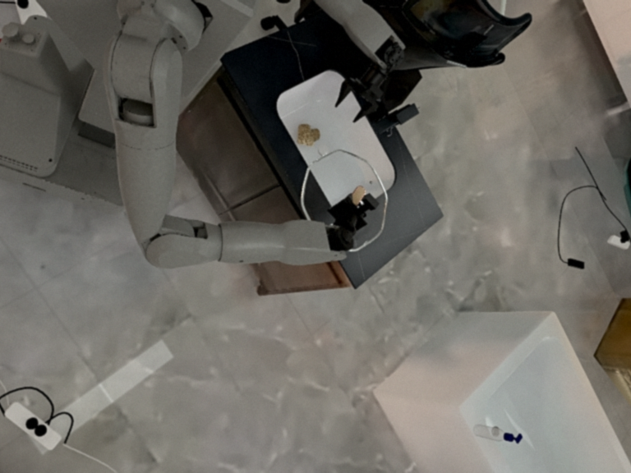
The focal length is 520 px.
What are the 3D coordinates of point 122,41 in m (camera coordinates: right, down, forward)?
(-0.335, -0.338, 0.918)

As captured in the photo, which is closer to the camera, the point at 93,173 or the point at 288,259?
the point at 288,259

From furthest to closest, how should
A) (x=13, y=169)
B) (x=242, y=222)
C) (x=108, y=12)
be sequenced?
(x=13, y=169) → (x=242, y=222) → (x=108, y=12)

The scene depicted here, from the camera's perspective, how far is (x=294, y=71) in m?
1.66

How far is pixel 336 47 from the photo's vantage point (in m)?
1.76

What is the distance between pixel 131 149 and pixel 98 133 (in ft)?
2.79

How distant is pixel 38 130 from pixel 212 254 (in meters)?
0.79

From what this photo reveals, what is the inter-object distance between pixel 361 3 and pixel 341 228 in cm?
65.1

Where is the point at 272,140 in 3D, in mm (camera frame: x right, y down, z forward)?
(-130, -289, 1587)

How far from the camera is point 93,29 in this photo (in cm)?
111.6

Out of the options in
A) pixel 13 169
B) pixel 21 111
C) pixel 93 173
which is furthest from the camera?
pixel 93 173

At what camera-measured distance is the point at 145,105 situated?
1022 millimetres

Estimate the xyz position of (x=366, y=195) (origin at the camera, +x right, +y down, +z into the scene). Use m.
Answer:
(0.139, -0.112, 1.436)

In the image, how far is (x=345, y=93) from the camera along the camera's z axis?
1.54 meters

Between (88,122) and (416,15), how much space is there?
106.7 cm

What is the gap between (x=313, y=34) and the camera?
1.72m

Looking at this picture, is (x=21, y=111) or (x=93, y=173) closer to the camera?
(x=21, y=111)

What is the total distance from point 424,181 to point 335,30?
60.3 cm

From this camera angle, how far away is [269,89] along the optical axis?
1.60 metres

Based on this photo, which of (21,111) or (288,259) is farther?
(21,111)

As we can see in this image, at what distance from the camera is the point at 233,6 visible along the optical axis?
94.9cm

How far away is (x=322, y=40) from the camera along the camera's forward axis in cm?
173.2

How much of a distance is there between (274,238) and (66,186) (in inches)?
35.14
